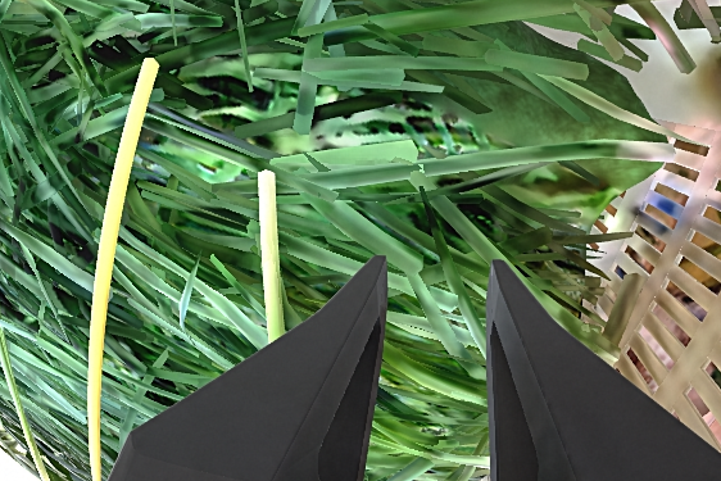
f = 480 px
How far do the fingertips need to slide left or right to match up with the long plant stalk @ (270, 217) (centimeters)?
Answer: 5.1 centimeters to the left
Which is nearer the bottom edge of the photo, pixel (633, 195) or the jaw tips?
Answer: the jaw tips
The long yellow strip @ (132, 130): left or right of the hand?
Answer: left
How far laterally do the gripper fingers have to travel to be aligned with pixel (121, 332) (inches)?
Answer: 5.2 inches to the left
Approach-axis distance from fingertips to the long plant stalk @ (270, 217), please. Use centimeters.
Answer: 2.4 centimeters
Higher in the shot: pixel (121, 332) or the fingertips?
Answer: the fingertips
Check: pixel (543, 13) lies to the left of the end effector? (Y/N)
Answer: N
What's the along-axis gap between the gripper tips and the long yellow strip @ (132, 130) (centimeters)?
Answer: 3.3 centimeters
